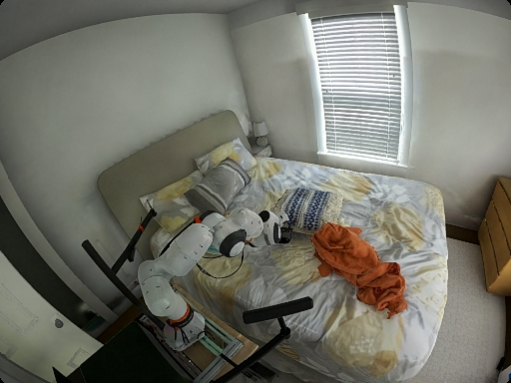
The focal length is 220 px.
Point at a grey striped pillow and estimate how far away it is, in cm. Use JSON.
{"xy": [205, 194], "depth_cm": 166.1}
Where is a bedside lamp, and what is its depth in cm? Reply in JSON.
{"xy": [258, 128], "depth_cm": 264.4}
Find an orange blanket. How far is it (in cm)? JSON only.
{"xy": [341, 247], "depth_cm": 109.2}
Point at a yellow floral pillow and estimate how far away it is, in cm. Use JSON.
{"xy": [233, 150], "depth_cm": 213.6}
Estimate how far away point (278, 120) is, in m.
2.596
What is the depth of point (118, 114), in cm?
147.7
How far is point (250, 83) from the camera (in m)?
2.516
